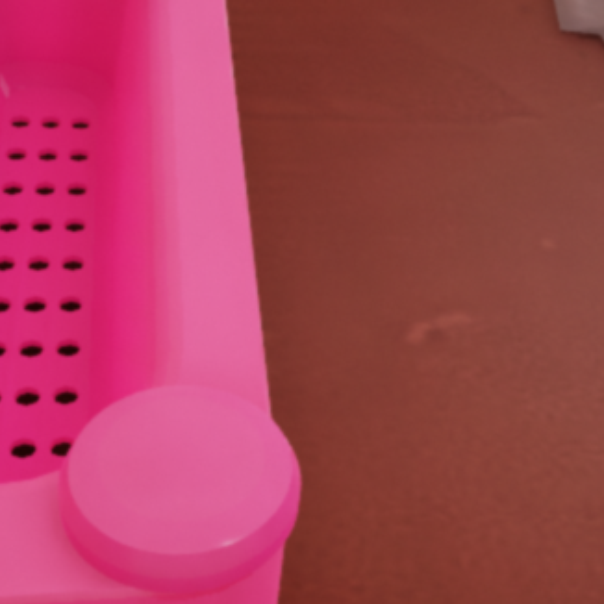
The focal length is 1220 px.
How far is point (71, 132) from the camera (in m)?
0.301
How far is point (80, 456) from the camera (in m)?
0.149
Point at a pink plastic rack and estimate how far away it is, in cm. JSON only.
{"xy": [132, 508], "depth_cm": 14.4}
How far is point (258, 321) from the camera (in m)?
0.182
